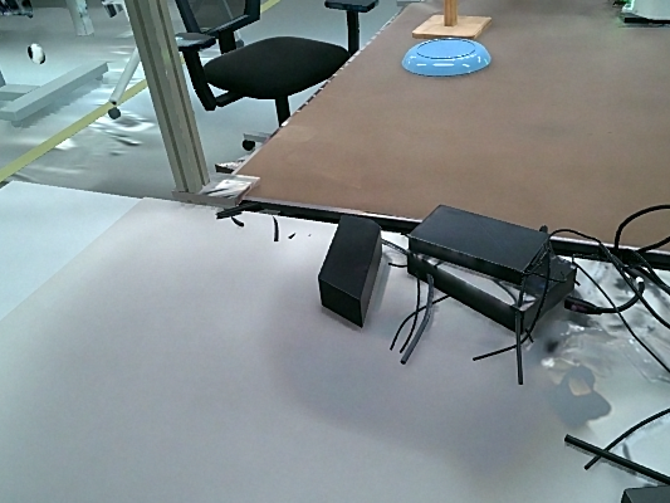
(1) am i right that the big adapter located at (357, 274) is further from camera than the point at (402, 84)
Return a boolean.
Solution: False
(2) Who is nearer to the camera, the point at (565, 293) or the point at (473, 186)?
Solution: The point at (565, 293).
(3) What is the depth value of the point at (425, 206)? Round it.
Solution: 92 cm.
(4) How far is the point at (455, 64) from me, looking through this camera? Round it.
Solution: 133 cm.
